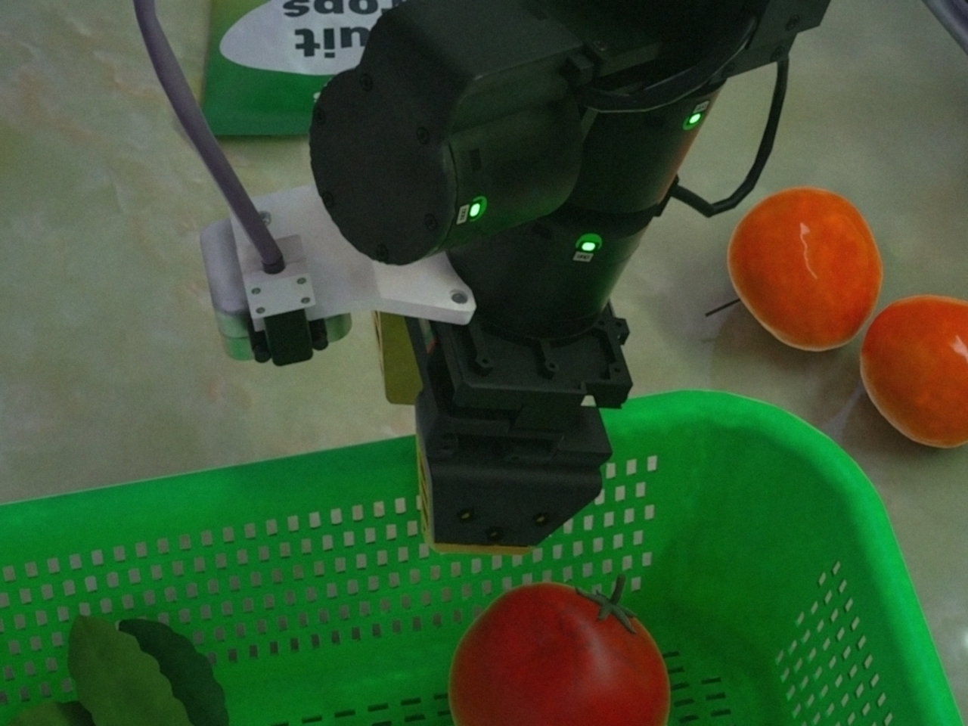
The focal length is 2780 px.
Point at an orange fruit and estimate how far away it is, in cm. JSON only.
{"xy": [811, 241], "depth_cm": 103.7}
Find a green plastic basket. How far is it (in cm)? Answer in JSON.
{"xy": [789, 525], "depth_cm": 94.6}
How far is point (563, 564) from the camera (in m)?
0.972
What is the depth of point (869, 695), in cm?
90.3
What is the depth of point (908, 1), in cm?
118.9
